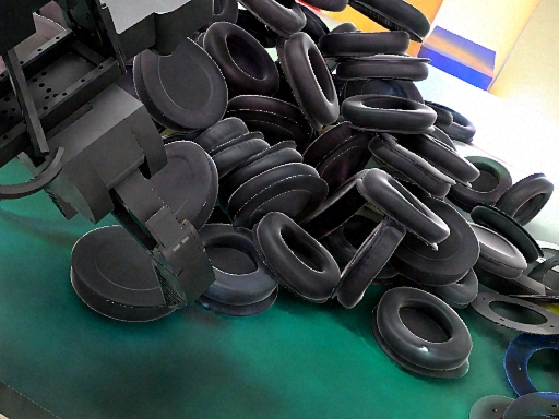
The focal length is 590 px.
Input: Estimate depth: the point at (424, 72). In cm, please. A rough figure will do. Number only.
Output: 58
Input: Which is closer to the camera if you compare the point at (548, 213) and the point at (450, 273)?
Output: point at (450, 273)
Input: Depth of the black ring @ (301, 270) from the viewer (cm)? A rough figure will do. Number only.
Output: 50
Input: quick check: the flat ring @ (554, 325) or the point at (59, 118) closer to cam?
Output: point at (59, 118)
Input: please estimate depth for the point at (244, 160)
In cm, please. A rough figure will do. Number only.
Output: 54
Input: Let me know the depth of the point at (118, 106). In cm, please. A rough figure will do. Number only.
Output: 31
Input: I want to know how far the point at (164, 253) is from the camera. In cm, please. A rough figure will do. Number only.
Output: 33
Input: What is the Euclidean distance between the point at (548, 213) and the flat ring @ (554, 325) (cm)? A rough figure will do. Number only.
Output: 36
